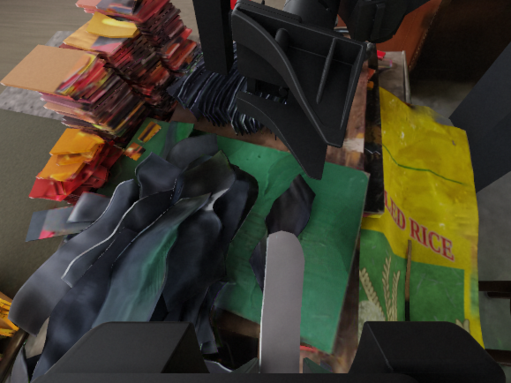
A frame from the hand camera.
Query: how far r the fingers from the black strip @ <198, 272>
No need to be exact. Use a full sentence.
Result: The Euclidean distance from the gripper fingertips to the black strip @ <198, 272> is 13 centimetres.
